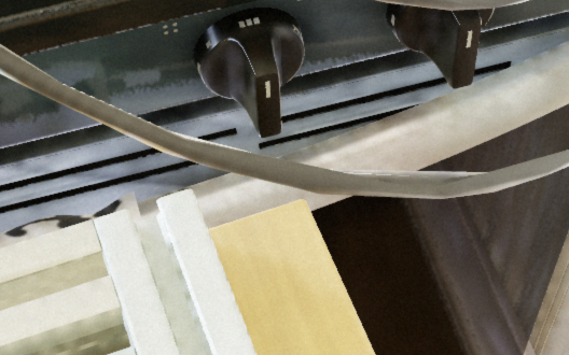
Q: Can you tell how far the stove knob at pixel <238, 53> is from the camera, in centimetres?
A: It's roughly 54.5 centimetres from the lens.
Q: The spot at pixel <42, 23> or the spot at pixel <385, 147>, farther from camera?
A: The spot at pixel <385, 147> is further.
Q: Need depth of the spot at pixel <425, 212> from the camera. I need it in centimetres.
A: Roughly 76.8 centimetres from the viewpoint.
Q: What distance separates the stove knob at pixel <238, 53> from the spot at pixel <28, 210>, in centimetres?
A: Roughly 16.4 centimetres in a straight line.
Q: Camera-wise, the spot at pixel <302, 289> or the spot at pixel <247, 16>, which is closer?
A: Pretty sure it's the spot at pixel <302, 289>.
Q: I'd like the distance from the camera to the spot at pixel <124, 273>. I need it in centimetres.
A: It's about 42.0 centimetres away.
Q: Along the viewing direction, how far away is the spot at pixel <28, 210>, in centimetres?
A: Around 63.8 centimetres.
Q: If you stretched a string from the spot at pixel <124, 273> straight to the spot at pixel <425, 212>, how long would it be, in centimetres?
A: About 37.7 centimetres apart.
